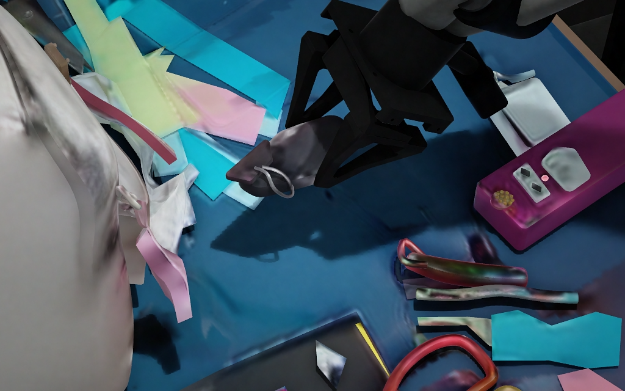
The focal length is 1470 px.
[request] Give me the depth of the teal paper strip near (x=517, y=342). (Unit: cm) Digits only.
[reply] 103.7
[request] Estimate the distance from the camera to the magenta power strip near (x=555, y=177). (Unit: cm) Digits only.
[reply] 108.4
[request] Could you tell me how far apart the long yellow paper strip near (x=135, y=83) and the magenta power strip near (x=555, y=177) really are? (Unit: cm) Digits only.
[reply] 34.0
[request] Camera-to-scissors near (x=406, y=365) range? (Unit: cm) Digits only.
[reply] 102.1
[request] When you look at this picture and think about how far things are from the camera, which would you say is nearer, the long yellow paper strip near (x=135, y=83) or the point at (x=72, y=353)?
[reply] point at (x=72, y=353)
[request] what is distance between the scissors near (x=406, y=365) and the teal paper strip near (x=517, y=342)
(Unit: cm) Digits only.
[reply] 8.2
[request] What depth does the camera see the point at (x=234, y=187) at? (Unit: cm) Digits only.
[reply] 111.8
